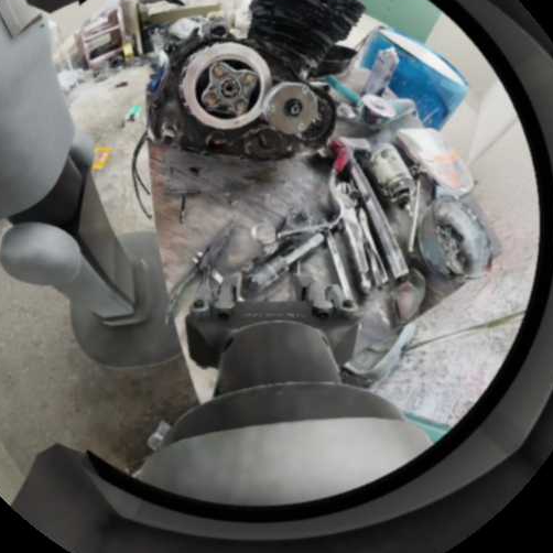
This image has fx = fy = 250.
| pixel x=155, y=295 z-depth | 81.7cm |
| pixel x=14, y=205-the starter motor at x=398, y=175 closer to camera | pixel x=14, y=205 |
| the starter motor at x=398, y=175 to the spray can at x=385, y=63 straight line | 39.9cm |
